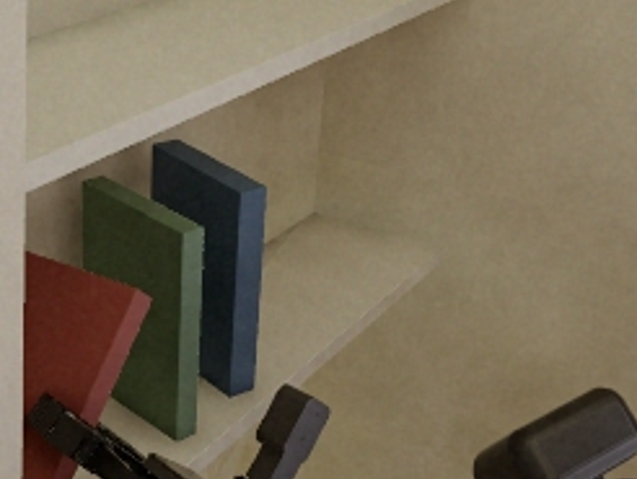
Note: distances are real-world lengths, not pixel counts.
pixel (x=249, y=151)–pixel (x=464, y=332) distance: 0.4 meters
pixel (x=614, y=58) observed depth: 1.5 meters
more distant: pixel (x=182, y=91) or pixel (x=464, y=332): Pixel (x=464, y=332)
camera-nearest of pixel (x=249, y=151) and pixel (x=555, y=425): Pixel (x=555, y=425)
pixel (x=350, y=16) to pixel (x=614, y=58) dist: 0.4 meters
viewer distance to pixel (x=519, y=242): 1.6 meters
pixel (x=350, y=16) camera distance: 1.3 meters
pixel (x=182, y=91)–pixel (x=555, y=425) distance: 0.5 meters
